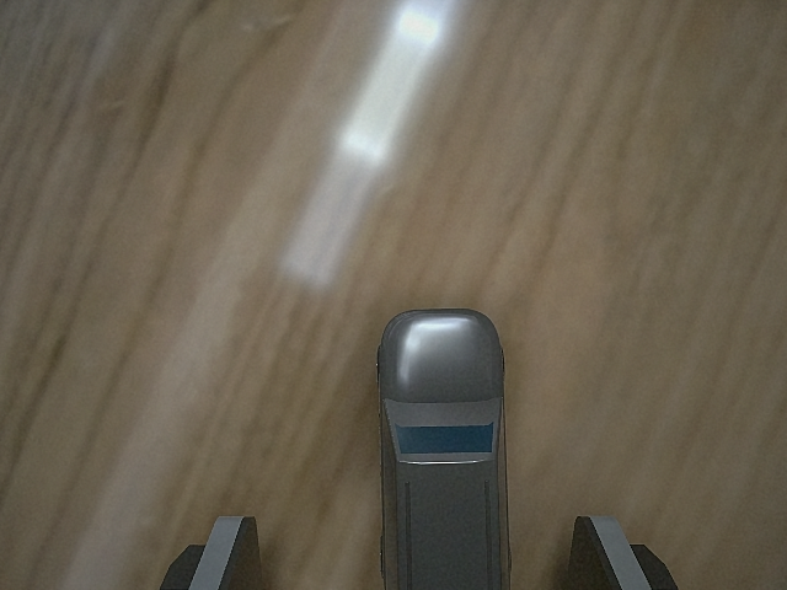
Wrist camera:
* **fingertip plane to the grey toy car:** 13 millimeters
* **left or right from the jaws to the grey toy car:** right
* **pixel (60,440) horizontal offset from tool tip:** 88 millimeters to the left
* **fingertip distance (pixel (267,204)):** 89 millimeters
